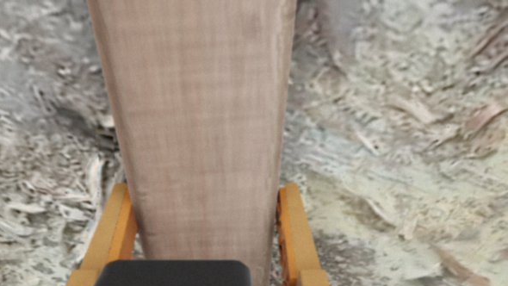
### Should the TCP slide left or right to align with the wood shavings seen at (489,276)?
A. right
B. left
A

### Along the direction of approach, how far does the wood shavings seen at (489,276) lie ahead of the tips? A rough figure will do.
2 centimeters

